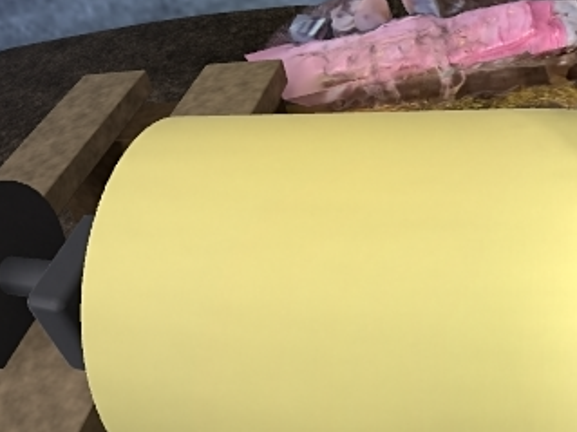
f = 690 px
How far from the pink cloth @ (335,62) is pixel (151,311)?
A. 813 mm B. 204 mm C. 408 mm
A.
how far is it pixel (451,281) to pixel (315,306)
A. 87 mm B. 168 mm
A.
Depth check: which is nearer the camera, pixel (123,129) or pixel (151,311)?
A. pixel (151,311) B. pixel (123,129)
A.
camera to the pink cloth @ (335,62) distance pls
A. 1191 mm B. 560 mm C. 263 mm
A.
